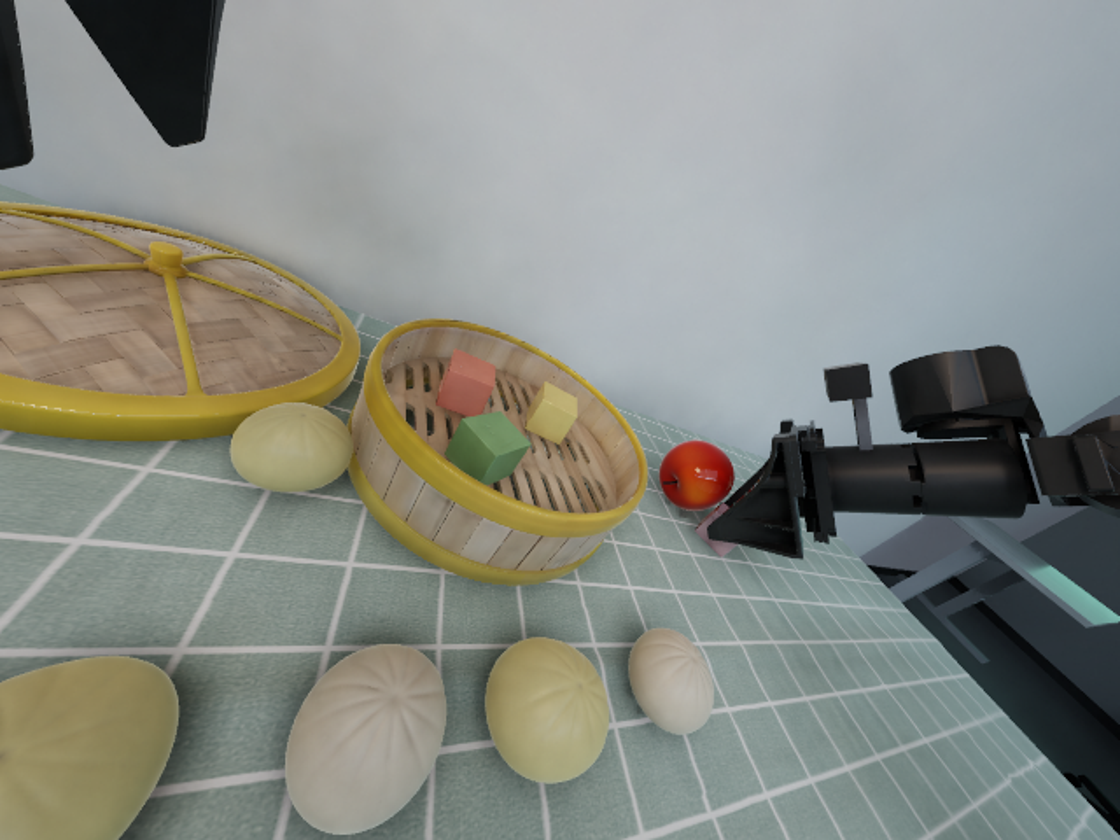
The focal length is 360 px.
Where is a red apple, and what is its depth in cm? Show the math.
Location: (690, 480)
Edge pixels: (670, 501), (721, 449)
Span in the image = √((721 - 670)² + (501 - 449)²) = 73 px
Real span ≈ 7.5 cm
Depth = focal length × real span / span in the image = 360 × 7.5 / 73 = 37.0 cm
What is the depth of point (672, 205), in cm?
37.2
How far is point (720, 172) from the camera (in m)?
0.363
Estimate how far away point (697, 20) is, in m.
0.286
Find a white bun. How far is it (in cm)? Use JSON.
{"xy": [364, 781], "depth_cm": 10.8}
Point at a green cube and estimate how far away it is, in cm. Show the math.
Location: (494, 438)
Edge pixels: (458, 426), (517, 465)
Span in the image = √((517 - 458)² + (465 - 426)²) = 71 px
Real span ≈ 4.7 cm
Depth = focal length × real span / span in the image = 360 × 4.7 / 71 = 23.8 cm
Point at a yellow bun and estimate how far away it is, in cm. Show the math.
Location: (536, 688)
Edge pixels: (486, 710), (608, 710)
Span in the image = 608 - 486 = 122 px
Real span ≈ 5.3 cm
Depth = focal length × real span / span in the image = 360 × 5.3 / 122 = 15.6 cm
